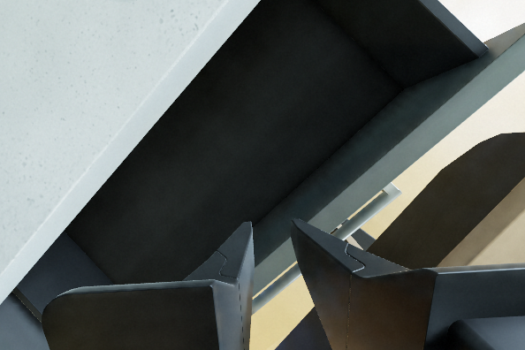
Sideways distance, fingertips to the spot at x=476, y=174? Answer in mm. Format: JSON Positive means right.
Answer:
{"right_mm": 280}
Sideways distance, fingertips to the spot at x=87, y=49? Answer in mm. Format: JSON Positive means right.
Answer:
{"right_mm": -142}
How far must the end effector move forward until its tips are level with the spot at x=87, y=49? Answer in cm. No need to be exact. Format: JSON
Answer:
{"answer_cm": 9}
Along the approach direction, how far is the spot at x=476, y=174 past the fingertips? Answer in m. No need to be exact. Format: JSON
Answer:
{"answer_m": 0.16}
